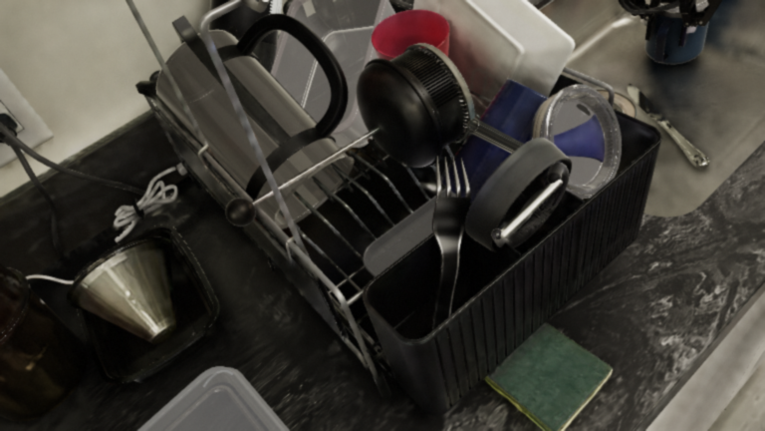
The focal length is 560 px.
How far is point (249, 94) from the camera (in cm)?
50.2
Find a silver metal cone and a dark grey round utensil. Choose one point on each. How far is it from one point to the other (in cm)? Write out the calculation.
Silver metal cone: at (115, 282), depth ≈ 54.4 cm
Dark grey round utensil: at (519, 185), depth ≈ 35.4 cm
Offset in the image plane ≈ 35.5 cm
Depth offset = 54.4 − 35.4 = 19.0 cm
Total distance = √(offset in the image plane² + depth offset²) = √(35.5² + 19.0²) = 40.3 cm
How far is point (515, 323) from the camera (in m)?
0.427
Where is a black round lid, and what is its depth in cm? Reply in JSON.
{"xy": [409, 116], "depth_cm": 44.7}
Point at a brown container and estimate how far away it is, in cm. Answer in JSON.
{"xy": [47, 344], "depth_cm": 52.9}
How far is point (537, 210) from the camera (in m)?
0.412
